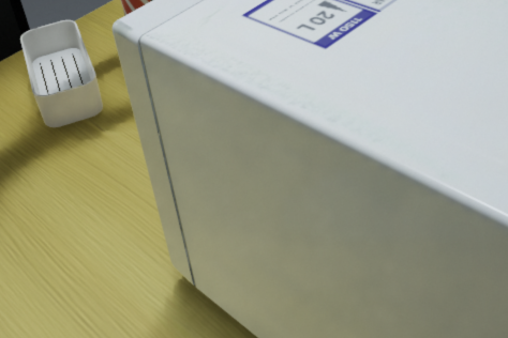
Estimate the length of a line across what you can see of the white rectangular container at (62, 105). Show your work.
Real size ≈ 7.3 cm
Edge pixels: (30, 82), (92, 64)
Size in the image = √((92 - 30)² + (82 - 64)²) = 65 px
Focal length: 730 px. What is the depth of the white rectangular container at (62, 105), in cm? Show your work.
Distance = focal length × real size / size in the image = 730 × 7.3 / 65 = 82.0 cm
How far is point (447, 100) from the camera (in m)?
0.344
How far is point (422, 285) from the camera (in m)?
0.345
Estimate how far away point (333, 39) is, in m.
0.402
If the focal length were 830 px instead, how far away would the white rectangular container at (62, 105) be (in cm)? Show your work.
Distance = focal length × real size / size in the image = 830 × 7.3 / 65 = 93.2 cm
